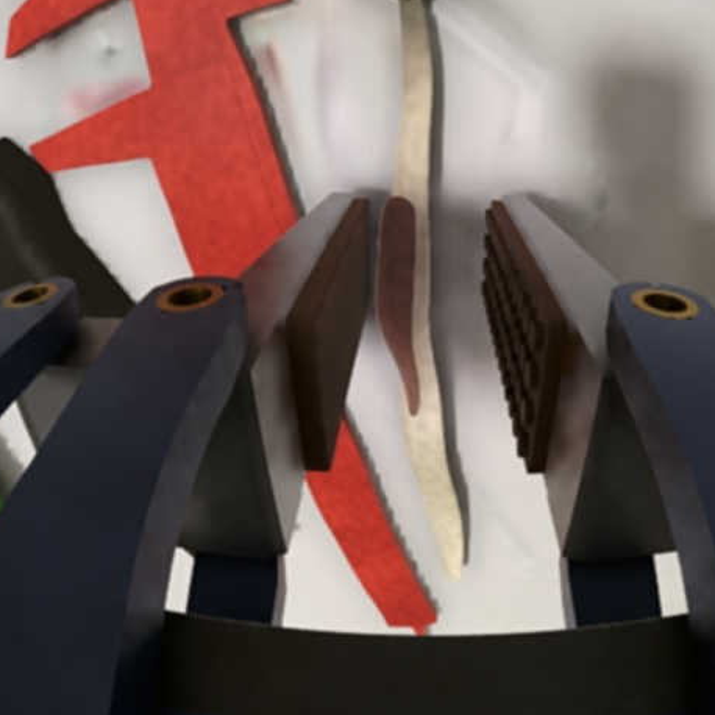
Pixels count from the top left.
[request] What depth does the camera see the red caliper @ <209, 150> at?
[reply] 10.4 centimeters
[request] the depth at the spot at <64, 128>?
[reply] 10.5 centimeters
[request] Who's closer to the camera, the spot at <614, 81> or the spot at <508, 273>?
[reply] The spot at <508, 273>
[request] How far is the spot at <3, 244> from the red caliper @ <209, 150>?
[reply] 6.1 centimeters
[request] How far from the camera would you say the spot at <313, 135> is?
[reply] 10.5 centimeters
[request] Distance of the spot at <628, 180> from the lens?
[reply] 10.0 centimeters
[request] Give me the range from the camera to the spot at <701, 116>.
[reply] 9.0 centimeters
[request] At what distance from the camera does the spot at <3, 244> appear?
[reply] 11.4 centimeters
